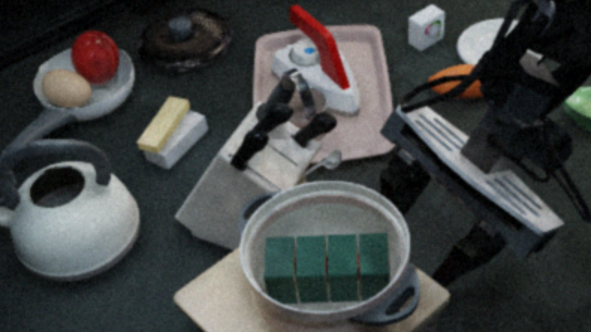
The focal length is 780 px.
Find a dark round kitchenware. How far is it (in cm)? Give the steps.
Position in the image: (165, 42)
Opposite edges: (139, 55), (230, 24)
Apparent size = sqrt((230 - 139)**2 + (55 - 24)**2) = 96 px
Real size ~ 11.5 cm
Depth = focal length * real size / apparent size = 780 * 11.5 / 96 = 93.4 cm
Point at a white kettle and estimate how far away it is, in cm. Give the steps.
Position in the image: (75, 226)
Opposite edges: (5, 152), (118, 261)
Apparent size = sqrt((118 - 5)**2 + (261 - 152)**2) = 157 px
Real size ~ 13.9 cm
Depth = focal length * real size / apparent size = 780 * 13.9 / 157 = 69.1 cm
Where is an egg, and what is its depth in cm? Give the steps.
Position in the image: (62, 80)
Opposite edges: (41, 88), (91, 88)
Apparent size = 91 - 41 = 50 px
Real size ~ 5.4 cm
Depth = focal length * real size / apparent size = 780 * 5.4 / 50 = 84.2 cm
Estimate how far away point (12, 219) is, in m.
0.728
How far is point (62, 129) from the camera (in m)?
0.876
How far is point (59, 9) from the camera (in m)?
1.019
